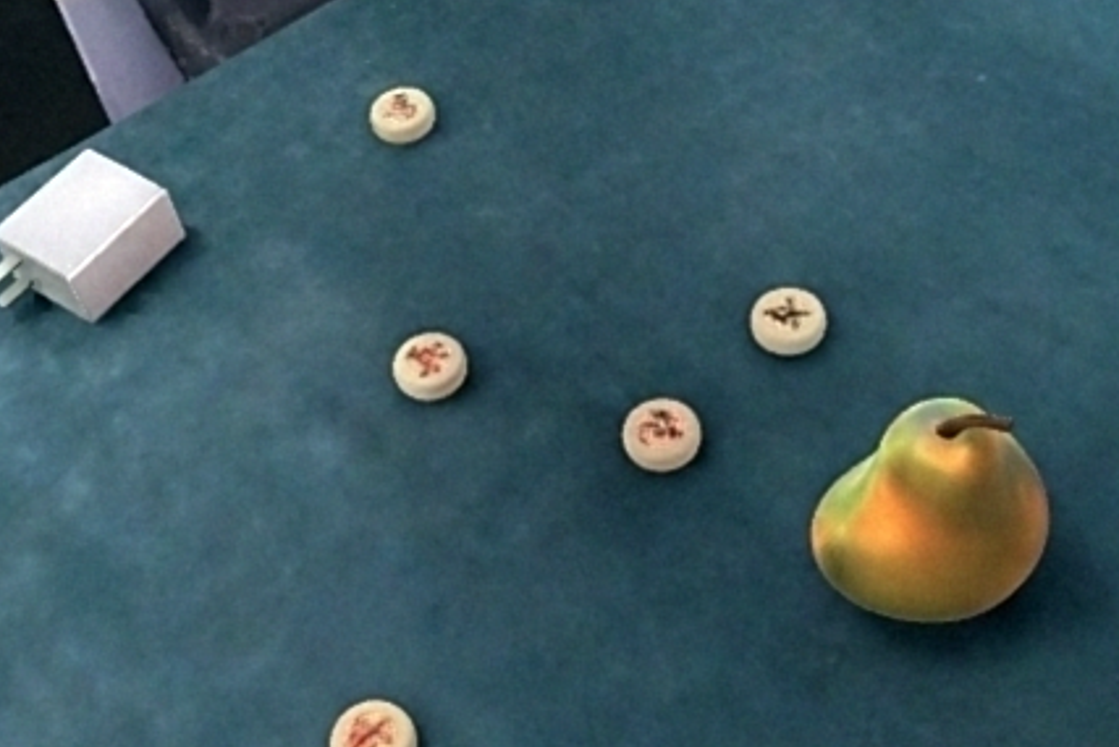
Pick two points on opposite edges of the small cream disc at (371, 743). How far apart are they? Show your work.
Physical size ≈ 2.7 cm
Endpoints: (330, 743), (416, 743)
Size in pixels = 416 − 330 = 86 px
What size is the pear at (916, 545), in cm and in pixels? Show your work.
Physical size ≈ 6.7 cm
Endpoints: (860, 605), (1016, 441)
Size in pixels = √((1016 − 860)² + (605 − 441)²) = 226 px
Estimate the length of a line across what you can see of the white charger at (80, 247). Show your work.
Physical size ≈ 5.3 cm
Endpoints: (34, 194), (122, 294)
Size in pixels = √((122 − 34)² + (294 − 194)²) = 133 px
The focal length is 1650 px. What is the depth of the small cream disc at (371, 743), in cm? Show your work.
Depth = focal length × physical size ÷ size in pixels = 1650 × 2.7 ÷ 86 = 51.8 cm
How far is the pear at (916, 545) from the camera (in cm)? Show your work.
Depth = focal length × physical size ÷ size in pixels = 1650 × 6.7 ÷ 226 = 48.9 cm
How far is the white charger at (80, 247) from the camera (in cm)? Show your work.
Depth = focal length × physical size ÷ size in pixels = 1650 × 5.3 ÷ 133 = 65.8 cm
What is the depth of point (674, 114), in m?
0.672
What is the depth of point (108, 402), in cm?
61.4
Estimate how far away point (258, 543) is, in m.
0.567
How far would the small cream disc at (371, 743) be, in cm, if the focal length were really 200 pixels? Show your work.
Depth = focal length × physical size ÷ size in pixels = 200 × 2.7 ÷ 86 = 6.3 cm
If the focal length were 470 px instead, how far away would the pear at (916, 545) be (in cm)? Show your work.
Depth = focal length × physical size ÷ size in pixels = 470 × 6.7 ÷ 226 = 13.9 cm
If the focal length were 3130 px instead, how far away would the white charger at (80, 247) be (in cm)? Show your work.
Depth = focal length × physical size ÷ size in pixels = 3130 × 5.3 ÷ 133 = 124.7 cm
